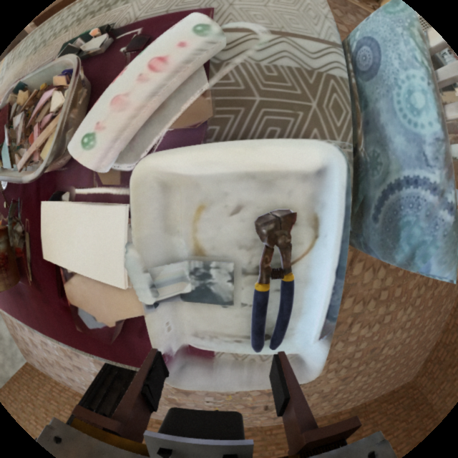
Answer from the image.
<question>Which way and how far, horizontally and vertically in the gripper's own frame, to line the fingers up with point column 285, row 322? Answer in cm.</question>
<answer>Right: 8.5 centimetres, then down: 5.8 centimetres.</answer>
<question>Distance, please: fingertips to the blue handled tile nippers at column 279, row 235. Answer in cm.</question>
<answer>14.8 centimetres.</answer>
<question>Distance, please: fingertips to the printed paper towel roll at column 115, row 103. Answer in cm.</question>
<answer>24.7 centimetres.</answer>
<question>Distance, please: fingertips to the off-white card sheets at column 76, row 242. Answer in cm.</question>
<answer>22.0 centimetres.</answer>
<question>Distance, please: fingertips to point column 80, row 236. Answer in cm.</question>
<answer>21.4 centimetres.</answer>
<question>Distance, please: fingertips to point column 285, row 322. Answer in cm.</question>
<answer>16.0 centimetres.</answer>
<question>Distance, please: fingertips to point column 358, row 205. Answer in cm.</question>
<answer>29.5 centimetres.</answer>
